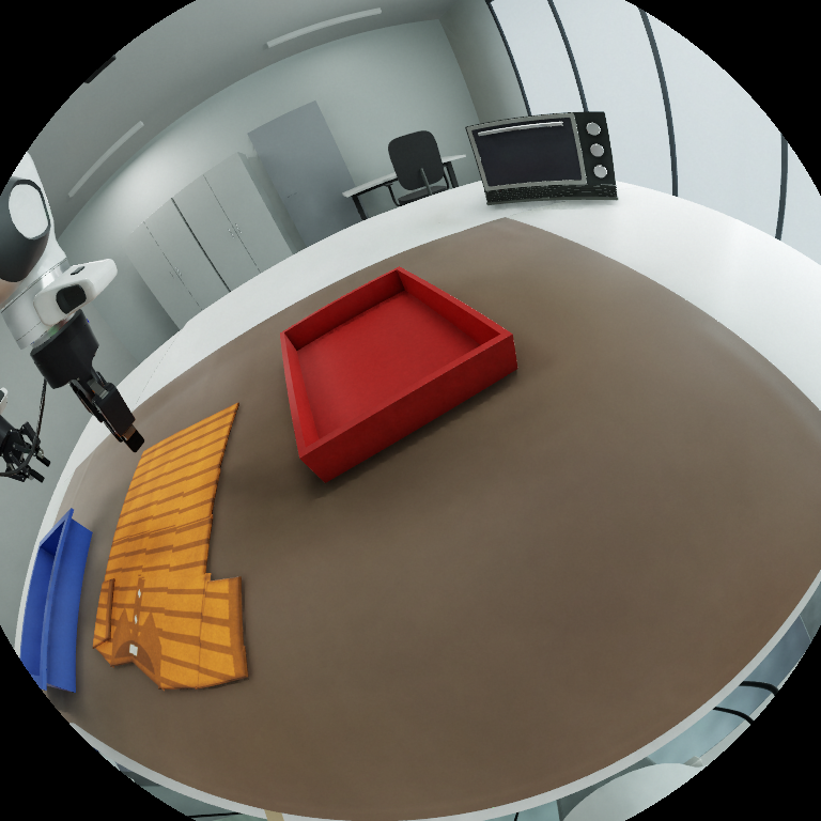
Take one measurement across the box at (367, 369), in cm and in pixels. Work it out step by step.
True span ≈ 21.6 cm
Edge pixels: (291, 414), (472, 308)
Apparent span = √((472 − 291)² + (414 − 308)²) = 210 px
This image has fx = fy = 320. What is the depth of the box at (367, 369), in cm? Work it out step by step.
Depth = focal length × true span ÷ apparent span = 320 × 21.6 ÷ 210 = 32.9 cm
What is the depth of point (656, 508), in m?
0.169
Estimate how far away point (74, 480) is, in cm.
63.3
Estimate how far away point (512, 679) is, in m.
0.135
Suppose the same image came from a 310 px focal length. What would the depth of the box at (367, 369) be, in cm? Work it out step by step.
Depth = focal length × true span ÷ apparent span = 310 × 21.6 ÷ 210 = 31.9 cm
